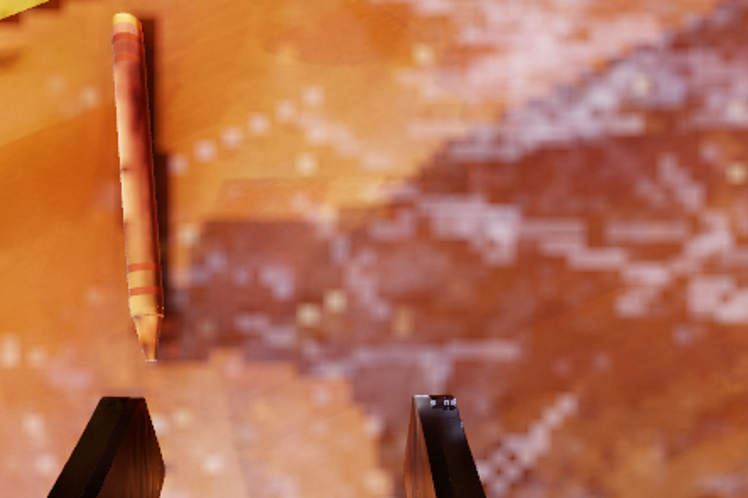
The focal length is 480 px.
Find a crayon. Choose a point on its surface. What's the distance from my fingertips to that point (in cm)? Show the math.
Where the fingertips would meet: pixel (282, 426), depth ≈ 8.8 cm
Crayon: pixel (147, 238), depth ≈ 11.9 cm
Forward = object depth - fingertip depth = 11.9 - 8.8 = 3.1 cm
Right of the fingertips ≈ -3.6 cm
Down from the fingertips ≈ -3.9 cm
Distance = sqrt(forward^2 + right^2 + down^2) = sqrt(3.1^2 + (-3.6)^2 + (-3.9)^2) = 6.1 cm
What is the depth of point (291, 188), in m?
0.128
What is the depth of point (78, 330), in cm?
12.4
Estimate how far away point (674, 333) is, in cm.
12.3
